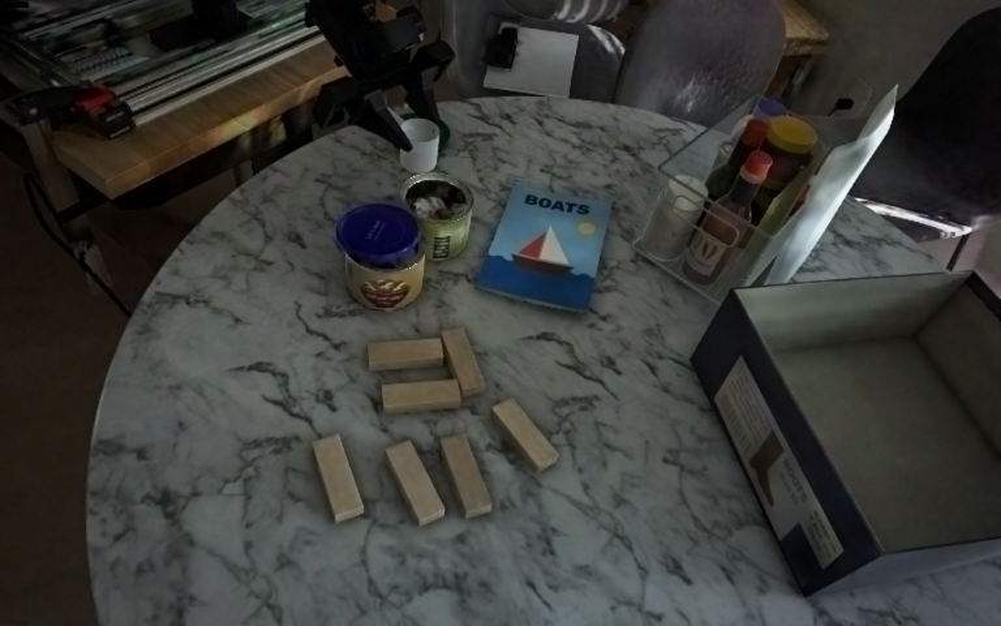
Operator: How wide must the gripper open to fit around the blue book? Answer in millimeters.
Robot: ~128 millimetres
